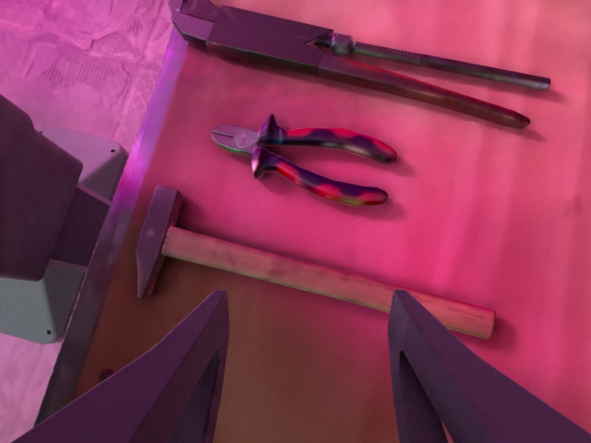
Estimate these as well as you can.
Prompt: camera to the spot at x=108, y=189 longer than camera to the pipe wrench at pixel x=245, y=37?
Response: yes

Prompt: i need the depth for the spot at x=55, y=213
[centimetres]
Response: ~56.5 centimetres

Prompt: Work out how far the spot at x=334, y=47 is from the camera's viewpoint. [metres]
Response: ~0.376 metres

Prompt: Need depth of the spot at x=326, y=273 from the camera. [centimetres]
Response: ~33.8 centimetres

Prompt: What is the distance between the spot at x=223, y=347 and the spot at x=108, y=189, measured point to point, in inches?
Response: ~40.4 inches

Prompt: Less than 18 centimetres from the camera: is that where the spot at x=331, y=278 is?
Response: no

